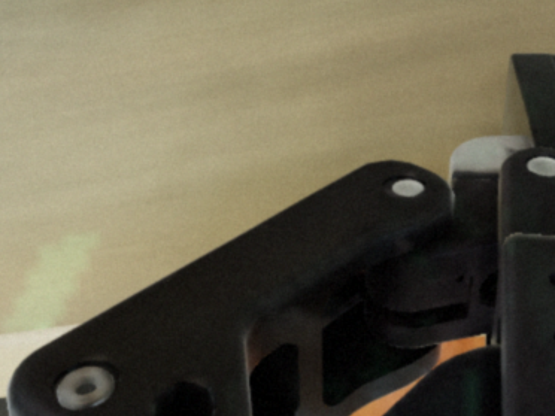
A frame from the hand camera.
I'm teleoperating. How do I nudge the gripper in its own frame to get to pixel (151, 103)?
Left: 8.0 cm / down: 2.3 cm / forward: 4.6 cm.
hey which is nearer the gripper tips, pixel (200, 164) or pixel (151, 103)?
Pixel (200, 164).
